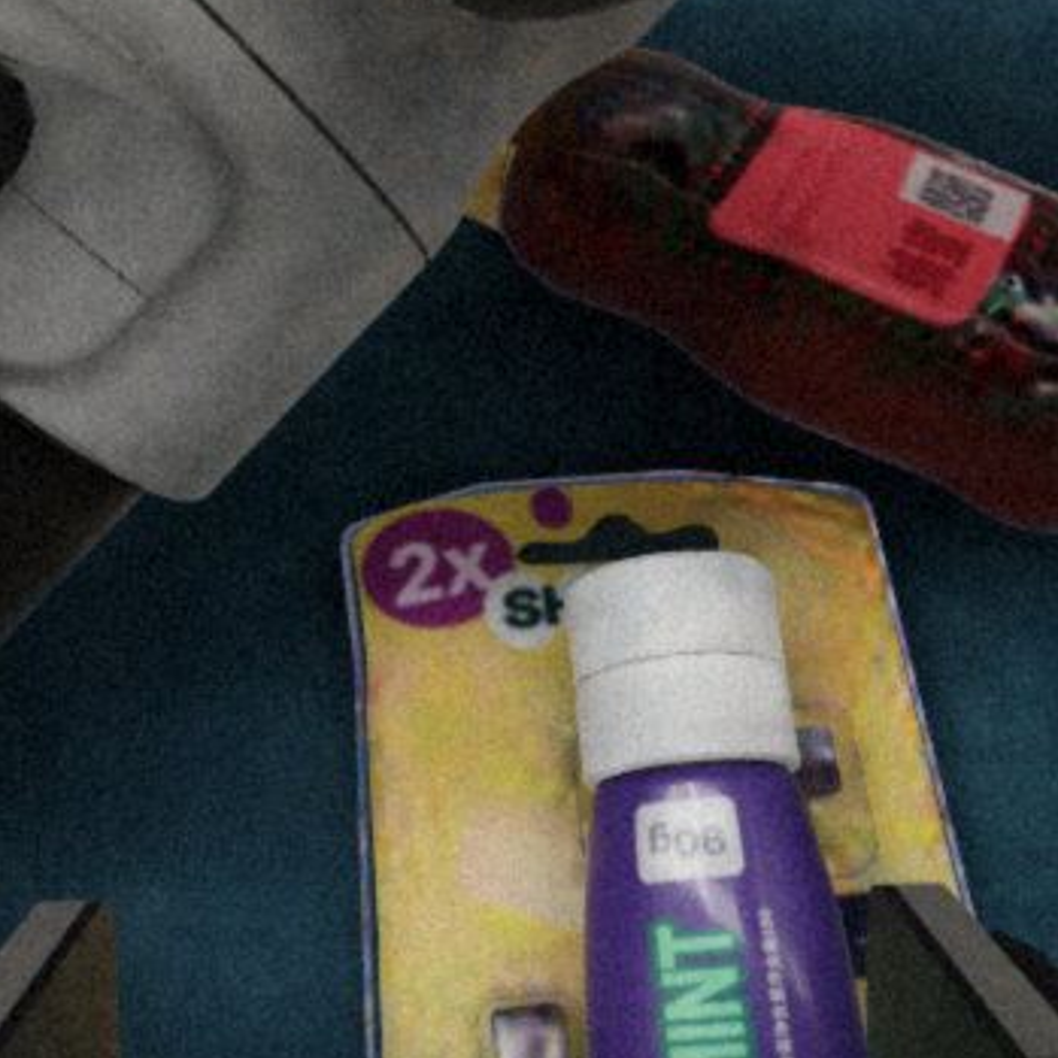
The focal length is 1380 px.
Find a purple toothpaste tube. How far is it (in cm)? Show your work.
Location: (686, 795)
Opposite edges: (582, 944), (845, 931)
Apparent size = √((845 - 582)² + (944 - 931)²) = 263 px
Actual size ≈ 3.6 cm
Depth = focal length · actual size / apparent size = 1380 · 3.6 / 263 = 18.9 cm
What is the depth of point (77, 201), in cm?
13.9
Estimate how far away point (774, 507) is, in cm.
25.5
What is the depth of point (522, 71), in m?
0.173
